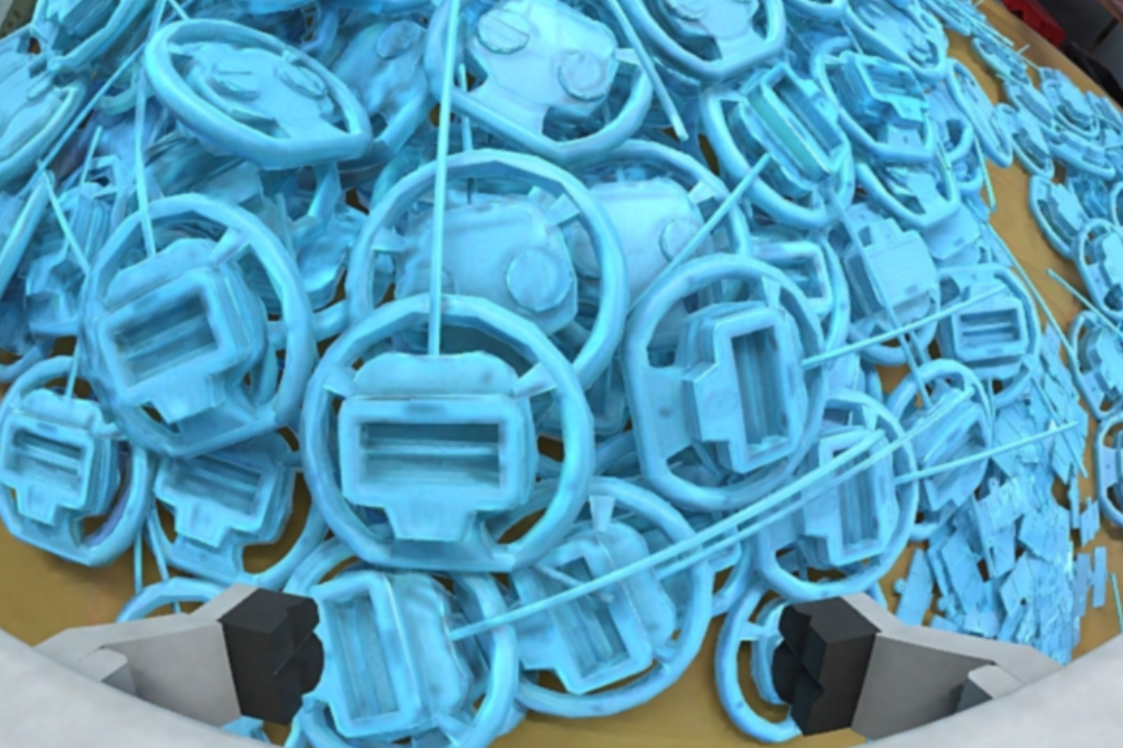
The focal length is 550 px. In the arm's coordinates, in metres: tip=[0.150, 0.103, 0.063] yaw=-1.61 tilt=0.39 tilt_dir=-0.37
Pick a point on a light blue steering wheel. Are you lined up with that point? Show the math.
Light blue steering wheel: pixel (415, 432)
Where the gripper would land: (504, 587)
Gap right in the picture ≈ -0.035 m
Gap up in the picture ≈ 0.056 m
Picture right, in the arm's axes = (cos(yaw), sin(yaw)) = (cos(-1.61), sin(-1.61)) = (-0.039, -0.999)
Picture up, in the arm's axes = (-sin(yaw), cos(yaw)) = (0.999, -0.039)
Move = gap right × picture right + gap up × picture up = -0.035 × (-0.039, -0.999) + 0.056 × (0.999, -0.039) = (0.057, 0.033) m
Goal = tip + move = (0.150, 0.103) + (0.057, 0.033) = (0.207, 0.136) m
Length of the move = √(0.057² + 0.033²) = 0.066 m
Lined up (within 0.02 m)? 0.066 ≥ 0.02, so no
